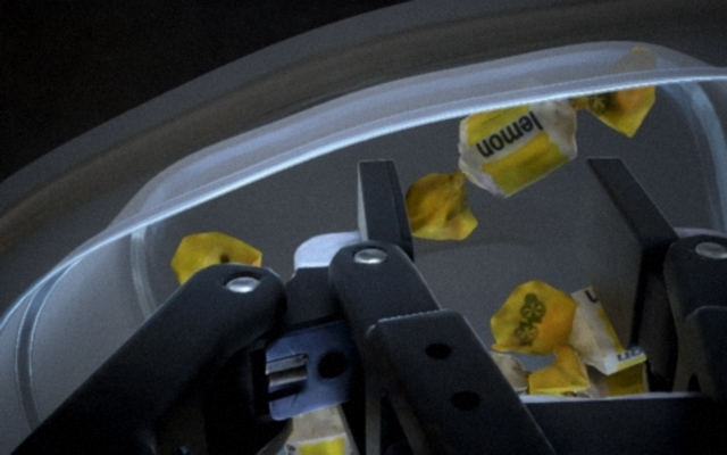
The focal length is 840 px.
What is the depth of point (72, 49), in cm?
15.8
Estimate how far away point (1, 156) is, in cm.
16.7
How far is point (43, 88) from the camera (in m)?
0.161
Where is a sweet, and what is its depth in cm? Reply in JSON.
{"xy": [536, 329], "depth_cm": 18.0}
